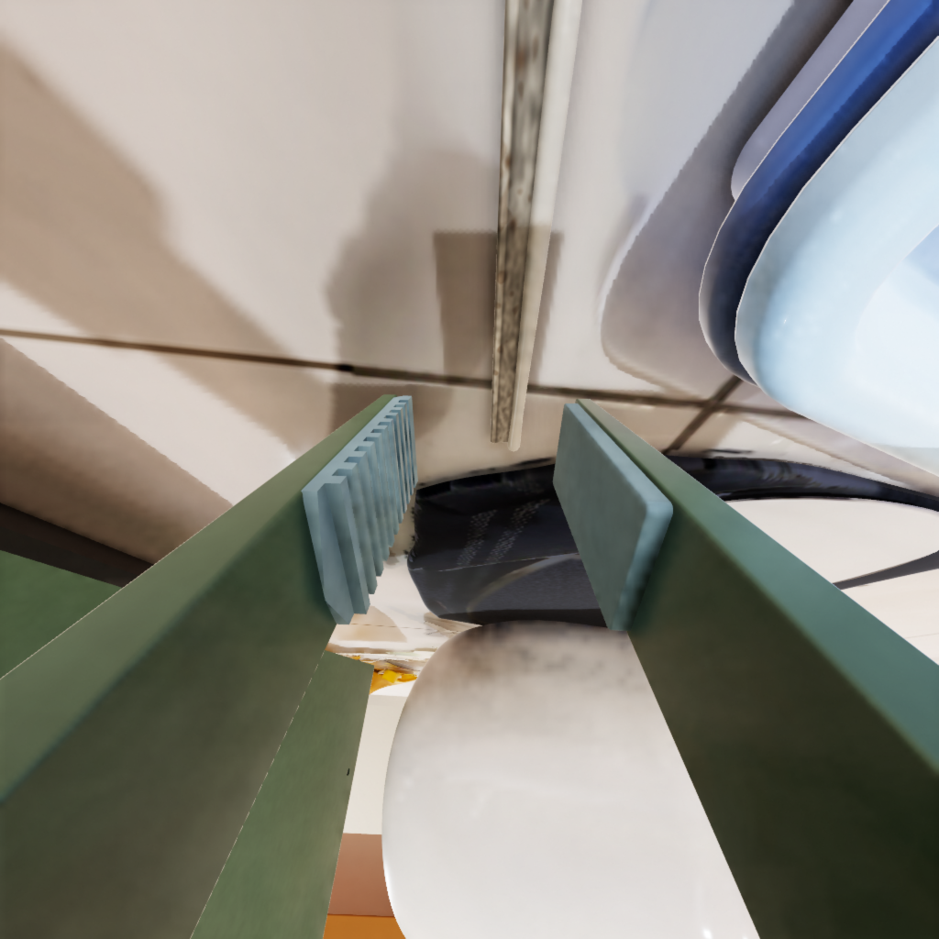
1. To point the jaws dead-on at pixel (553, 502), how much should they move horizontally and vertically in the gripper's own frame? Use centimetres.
3.0 cm to the right and 4.3 cm down
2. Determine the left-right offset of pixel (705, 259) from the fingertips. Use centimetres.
4.7 cm to the right
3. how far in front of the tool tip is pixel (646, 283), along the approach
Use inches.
approx. 0.4 in
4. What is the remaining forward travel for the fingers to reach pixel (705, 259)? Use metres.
approx. 0.007 m
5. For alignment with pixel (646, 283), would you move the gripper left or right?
right
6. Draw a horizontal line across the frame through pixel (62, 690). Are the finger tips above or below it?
above
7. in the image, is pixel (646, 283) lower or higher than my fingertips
higher
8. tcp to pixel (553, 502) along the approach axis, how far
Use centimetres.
approx. 3.9 cm
